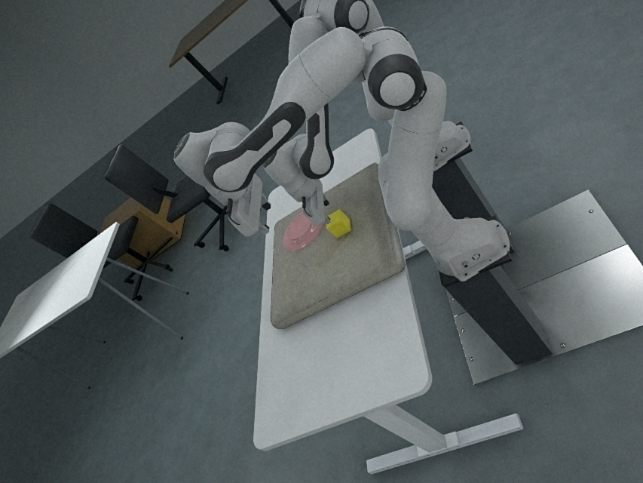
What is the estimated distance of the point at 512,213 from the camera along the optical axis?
2.123 metres

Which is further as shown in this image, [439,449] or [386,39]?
[439,449]

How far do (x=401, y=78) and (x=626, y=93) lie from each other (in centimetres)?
184.7

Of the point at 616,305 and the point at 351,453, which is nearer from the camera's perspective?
the point at 616,305

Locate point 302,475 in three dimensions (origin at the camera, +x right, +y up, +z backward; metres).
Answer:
(-0.084, -1.058, -2.056)

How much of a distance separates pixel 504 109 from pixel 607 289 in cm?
129.0

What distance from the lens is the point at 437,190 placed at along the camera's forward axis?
67.89 inches

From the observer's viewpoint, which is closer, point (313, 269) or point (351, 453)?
point (313, 269)

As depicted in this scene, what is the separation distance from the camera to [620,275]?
1653mm

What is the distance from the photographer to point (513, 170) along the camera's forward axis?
7.421 ft

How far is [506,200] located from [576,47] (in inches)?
41.18

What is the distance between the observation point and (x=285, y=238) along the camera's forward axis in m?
1.771

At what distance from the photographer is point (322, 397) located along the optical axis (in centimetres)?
130.0

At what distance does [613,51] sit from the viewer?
7.495 ft

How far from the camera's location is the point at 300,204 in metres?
1.948

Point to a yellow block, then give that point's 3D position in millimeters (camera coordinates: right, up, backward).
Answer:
[337,226], at (55, 50, -1538)

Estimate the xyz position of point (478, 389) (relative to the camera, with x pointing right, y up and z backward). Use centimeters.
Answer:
(62.0, -58.5, -176.5)

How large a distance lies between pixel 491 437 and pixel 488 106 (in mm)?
1864
